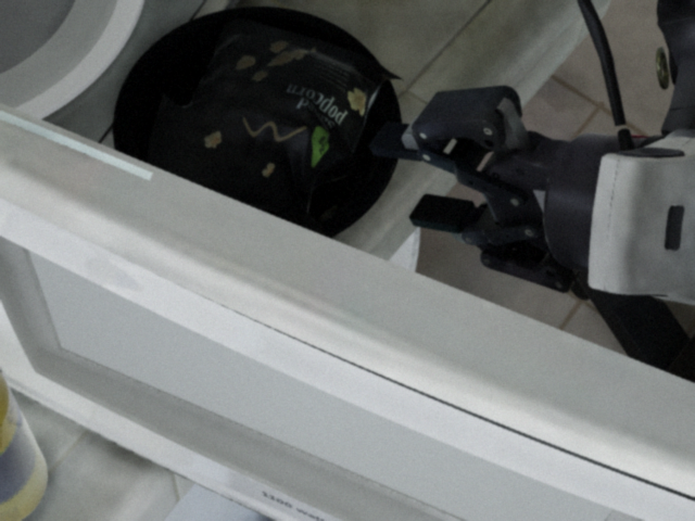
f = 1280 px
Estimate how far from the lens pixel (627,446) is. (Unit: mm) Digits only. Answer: 452
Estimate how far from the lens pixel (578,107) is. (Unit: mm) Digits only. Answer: 2005
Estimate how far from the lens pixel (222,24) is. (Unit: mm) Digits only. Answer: 828
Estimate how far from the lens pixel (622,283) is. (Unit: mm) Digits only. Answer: 581
